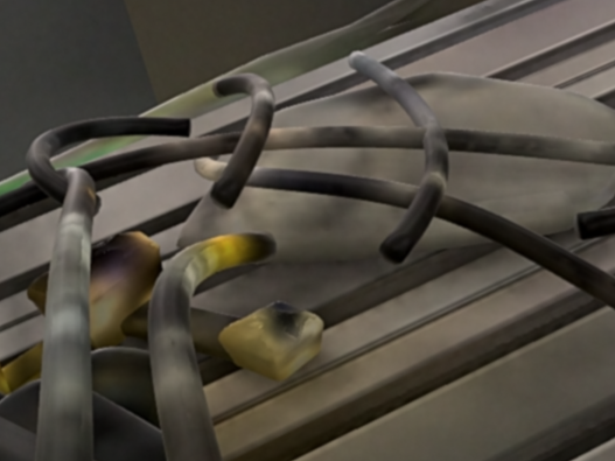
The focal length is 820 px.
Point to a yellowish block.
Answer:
(270, 350)

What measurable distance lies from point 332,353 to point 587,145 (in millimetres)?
79

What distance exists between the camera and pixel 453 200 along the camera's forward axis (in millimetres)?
177

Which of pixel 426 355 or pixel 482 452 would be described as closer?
pixel 482 452

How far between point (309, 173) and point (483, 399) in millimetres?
67

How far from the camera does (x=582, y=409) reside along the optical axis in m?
0.186

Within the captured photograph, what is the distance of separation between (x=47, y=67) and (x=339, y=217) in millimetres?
1582

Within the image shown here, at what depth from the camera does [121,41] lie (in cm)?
169.2

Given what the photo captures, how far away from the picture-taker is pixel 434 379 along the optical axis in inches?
8.13

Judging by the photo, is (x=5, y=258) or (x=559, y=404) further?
(x=5, y=258)

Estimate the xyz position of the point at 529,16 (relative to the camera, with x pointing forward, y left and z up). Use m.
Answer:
(0.300, -0.079, 0.076)

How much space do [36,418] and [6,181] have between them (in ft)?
1.003

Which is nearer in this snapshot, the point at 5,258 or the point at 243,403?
the point at 243,403

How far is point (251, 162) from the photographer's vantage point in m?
0.175

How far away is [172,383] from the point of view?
0.088m

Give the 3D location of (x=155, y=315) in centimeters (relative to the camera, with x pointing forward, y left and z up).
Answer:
(10.2, 1.9, -1.1)

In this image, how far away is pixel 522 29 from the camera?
0.967 ft

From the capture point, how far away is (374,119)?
234mm
